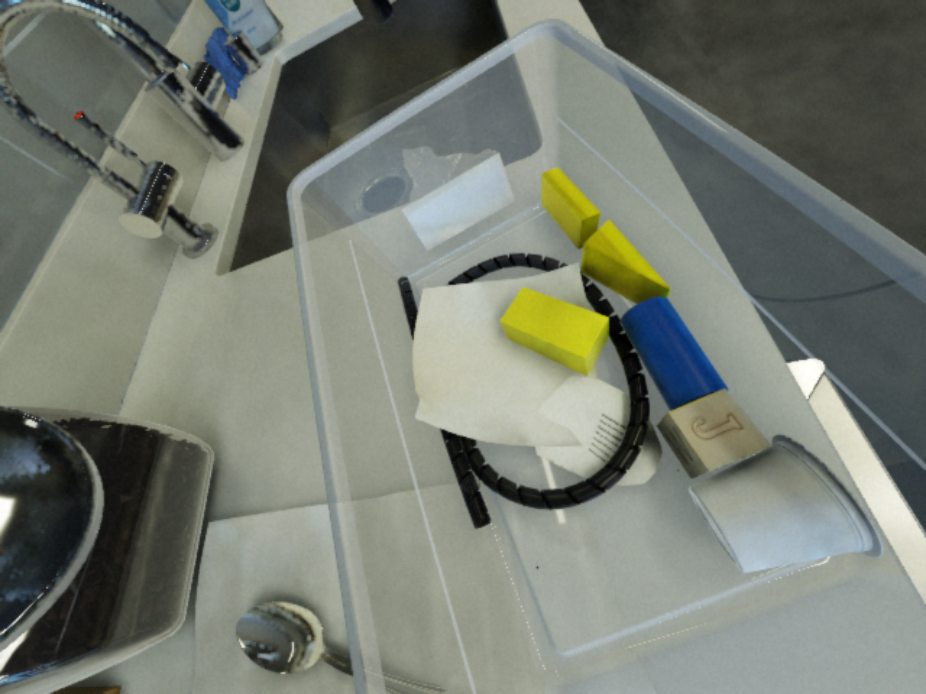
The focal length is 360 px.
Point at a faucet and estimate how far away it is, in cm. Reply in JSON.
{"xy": [120, 25], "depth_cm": 33.1}
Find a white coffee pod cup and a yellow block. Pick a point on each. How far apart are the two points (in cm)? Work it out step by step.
White coffee pod cup: at (771, 490), depth ≈ 14.4 cm
Yellow block: at (608, 250), depth ≈ 22.5 cm
Gap across the image ≈ 12.3 cm
Depth gap = 22.5 − 14.4 = 8.1 cm
Total distance = √(gap across the image² + depth gap²) = √(12.3² + 8.1²) = 14.7 cm
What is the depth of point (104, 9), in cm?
32.1
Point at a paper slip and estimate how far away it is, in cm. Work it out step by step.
Pixel: (588, 411)
Edges: (559, 465), (601, 380)
Apparent size = √((601 − 559)² + (465 − 380)²) = 95 px
True size ≈ 5.7 cm
Distance from the camera = focal length × true size / apparent size = 360 × 5.7 / 95 = 21.6 cm
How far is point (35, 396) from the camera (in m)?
0.34
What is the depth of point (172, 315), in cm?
43.5
